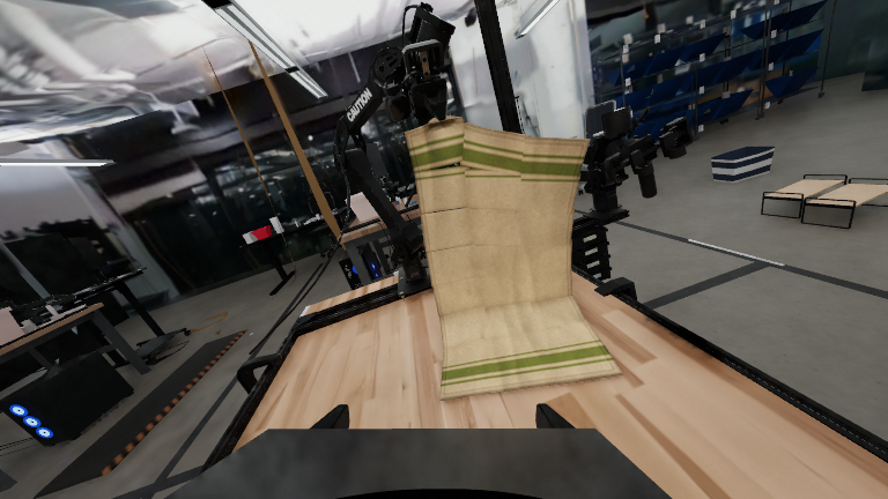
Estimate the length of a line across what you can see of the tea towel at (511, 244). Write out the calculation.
True size ≈ 38.9 cm
Opposite edges: (495, 129), (531, 388)
Size in the image = √((531 − 495)² + (388 − 129)²) = 261 px
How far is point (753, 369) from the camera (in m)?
0.33
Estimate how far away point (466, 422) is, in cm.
37.5
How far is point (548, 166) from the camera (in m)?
0.42
